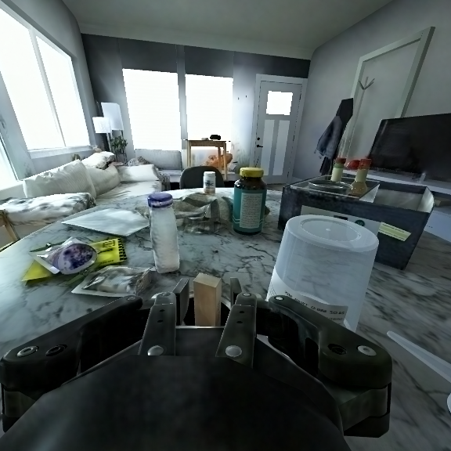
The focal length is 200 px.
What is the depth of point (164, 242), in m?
0.318
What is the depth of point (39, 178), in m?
1.337
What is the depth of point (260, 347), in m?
0.075
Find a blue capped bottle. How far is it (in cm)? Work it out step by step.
Pixel: (168, 261)
Endpoints: (151, 240), (177, 238)
Span in the image = √((177 - 151)² + (240 - 238)²) = 26 px
True span ≈ 4.2 cm
Distance from the camera = focal length × true span / span in the image = 200 × 4.2 / 26 = 32.3 cm
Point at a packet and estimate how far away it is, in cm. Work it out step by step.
Pixel: (123, 279)
Endpoints: (83, 279), (155, 282)
Span in the image = √((155 - 83)² + (282 - 279)²) = 72 px
True span ≈ 11.4 cm
Distance from the camera = focal length × true span / span in the image = 200 × 11.4 / 72 = 31.7 cm
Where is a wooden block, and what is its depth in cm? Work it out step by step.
Pixel: (207, 318)
Endpoints: (194, 299), (220, 299)
Span in the image = 220 - 194 = 26 px
True span ≈ 2.7 cm
Distance from the camera = focal length × true span / span in the image = 200 × 2.7 / 26 = 20.8 cm
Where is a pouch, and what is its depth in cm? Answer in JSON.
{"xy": [65, 256], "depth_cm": 33.5}
